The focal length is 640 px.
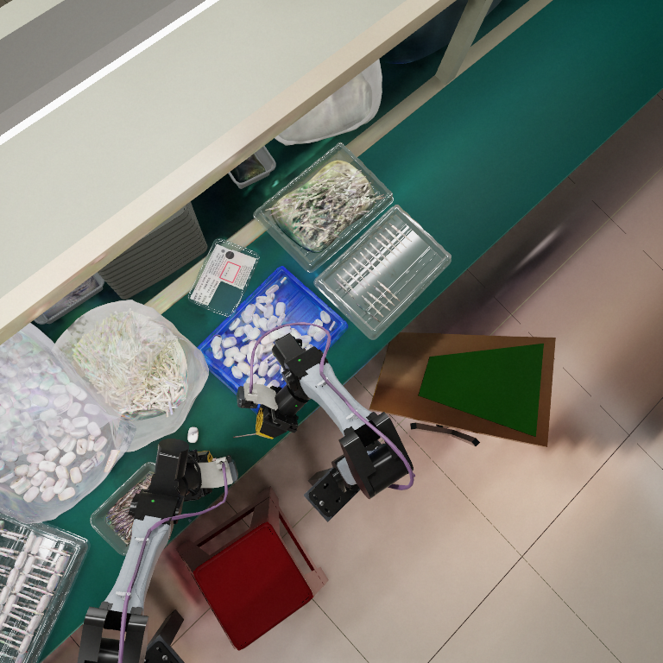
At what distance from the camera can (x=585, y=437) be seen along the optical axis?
2.33 meters

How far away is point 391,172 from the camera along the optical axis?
165.7 cm

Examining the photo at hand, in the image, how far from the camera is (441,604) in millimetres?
2128

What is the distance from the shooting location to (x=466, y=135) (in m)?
1.71

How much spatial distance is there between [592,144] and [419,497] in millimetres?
1250

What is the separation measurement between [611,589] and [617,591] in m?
0.02

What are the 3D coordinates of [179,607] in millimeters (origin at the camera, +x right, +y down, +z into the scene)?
(-482, 878, 2028)

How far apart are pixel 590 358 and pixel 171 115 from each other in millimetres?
1872

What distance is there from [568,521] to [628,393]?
1.781 feet

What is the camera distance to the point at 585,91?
1.79 metres

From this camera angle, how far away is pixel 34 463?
53.75 inches

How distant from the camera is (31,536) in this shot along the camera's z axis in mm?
1299

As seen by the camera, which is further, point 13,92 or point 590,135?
point 590,135

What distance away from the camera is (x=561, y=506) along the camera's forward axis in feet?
7.41

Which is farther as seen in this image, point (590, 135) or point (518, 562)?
point (518, 562)

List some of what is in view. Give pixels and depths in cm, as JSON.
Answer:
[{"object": "clear tray", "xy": [426, 258], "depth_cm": 160.8}, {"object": "clear rectangular container", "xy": [219, 294], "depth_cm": 151.8}]

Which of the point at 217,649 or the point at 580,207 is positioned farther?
the point at 580,207

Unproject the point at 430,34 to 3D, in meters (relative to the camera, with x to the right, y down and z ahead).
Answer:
(0.257, -0.772, 1.658)
